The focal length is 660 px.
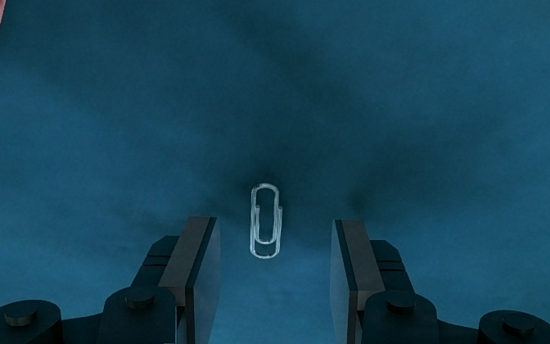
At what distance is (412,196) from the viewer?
0.507ft

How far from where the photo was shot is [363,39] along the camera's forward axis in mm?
123

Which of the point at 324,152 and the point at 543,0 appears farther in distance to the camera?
the point at 324,152

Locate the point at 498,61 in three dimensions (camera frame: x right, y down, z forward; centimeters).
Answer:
(4.3, -2.1, 12.6)

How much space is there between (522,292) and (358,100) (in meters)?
0.086

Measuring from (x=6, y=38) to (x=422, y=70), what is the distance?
0.080m

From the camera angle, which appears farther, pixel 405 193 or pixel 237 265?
pixel 237 265

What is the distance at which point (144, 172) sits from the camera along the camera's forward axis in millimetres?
150

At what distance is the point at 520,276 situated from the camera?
0.177 metres

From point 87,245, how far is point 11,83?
0.053m

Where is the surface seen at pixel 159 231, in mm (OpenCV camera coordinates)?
(-29, 15, 166)

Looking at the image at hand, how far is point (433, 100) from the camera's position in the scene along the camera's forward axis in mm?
133

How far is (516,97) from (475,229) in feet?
0.139

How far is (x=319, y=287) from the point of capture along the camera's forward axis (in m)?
0.182

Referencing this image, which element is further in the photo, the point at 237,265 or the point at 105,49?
the point at 237,265

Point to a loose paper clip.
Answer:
(254,208)

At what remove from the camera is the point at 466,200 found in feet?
0.508

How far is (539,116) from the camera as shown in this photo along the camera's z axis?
13.6cm
